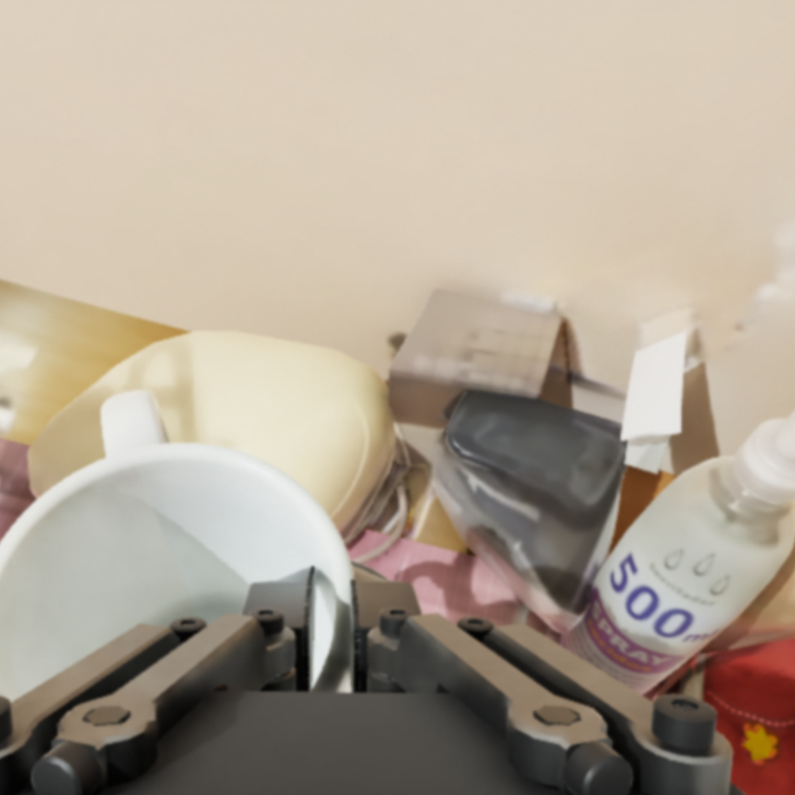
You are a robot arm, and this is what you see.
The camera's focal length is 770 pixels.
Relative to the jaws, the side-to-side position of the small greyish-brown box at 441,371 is 3 inches right.
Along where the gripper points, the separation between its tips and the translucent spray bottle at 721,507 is 4 inches.
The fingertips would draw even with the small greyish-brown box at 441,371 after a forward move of 11 inches.
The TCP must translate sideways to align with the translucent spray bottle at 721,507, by 6 inches right.
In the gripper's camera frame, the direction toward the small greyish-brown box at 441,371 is up.
